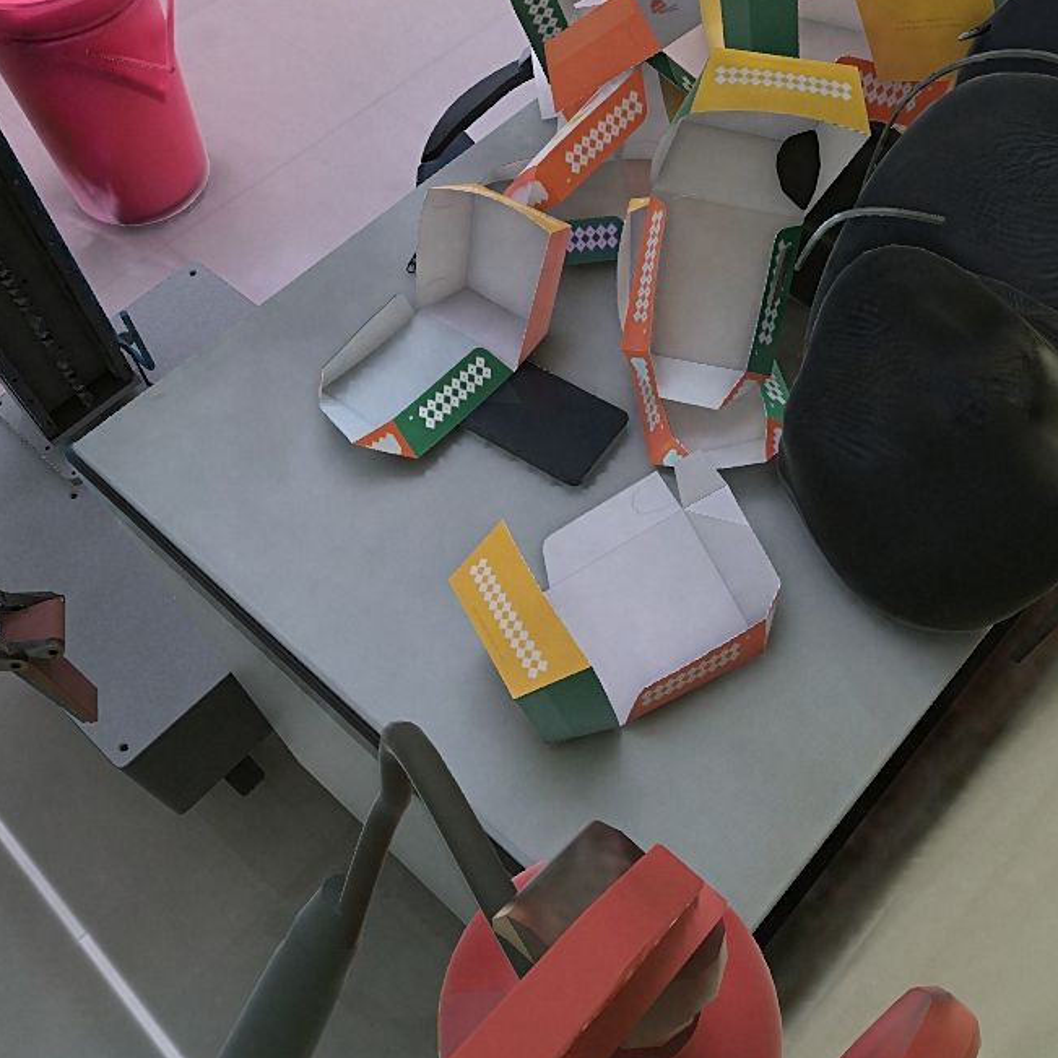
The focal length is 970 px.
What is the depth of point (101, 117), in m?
1.81
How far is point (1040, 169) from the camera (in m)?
0.45
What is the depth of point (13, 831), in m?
1.46
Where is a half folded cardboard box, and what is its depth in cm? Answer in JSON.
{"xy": [642, 589], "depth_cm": 64.3}
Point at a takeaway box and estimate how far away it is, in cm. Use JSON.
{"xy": [722, 320], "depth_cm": 68.7}
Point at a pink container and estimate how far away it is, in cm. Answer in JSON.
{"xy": [119, 90], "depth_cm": 178.3}
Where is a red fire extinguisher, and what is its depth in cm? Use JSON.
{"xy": [546, 1000], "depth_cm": 18.1}
